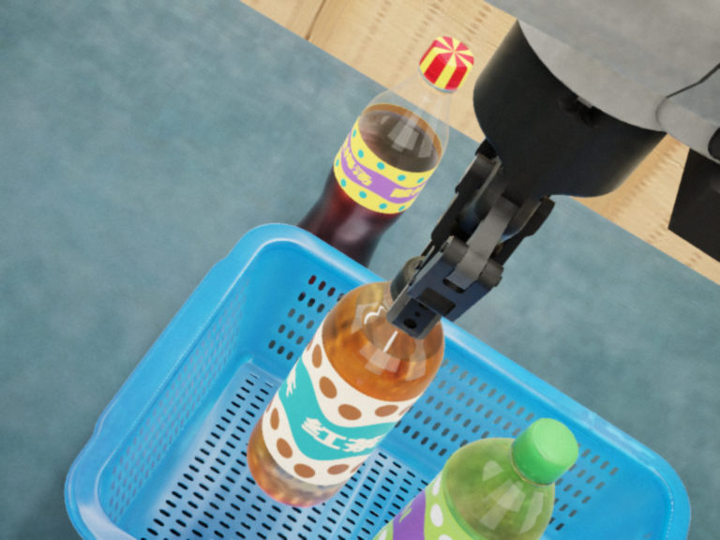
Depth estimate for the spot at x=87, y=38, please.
The depth is 915 millimetres.
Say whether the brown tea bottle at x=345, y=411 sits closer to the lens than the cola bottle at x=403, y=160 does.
yes
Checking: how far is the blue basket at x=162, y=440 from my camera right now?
It's roughly 676 millimetres from the lens.
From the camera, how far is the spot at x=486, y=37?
Close to 1579 millimetres.
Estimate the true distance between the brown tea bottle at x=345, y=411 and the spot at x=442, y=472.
Best guess: 82 millimetres.
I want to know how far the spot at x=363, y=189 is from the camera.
It's 742 millimetres away.
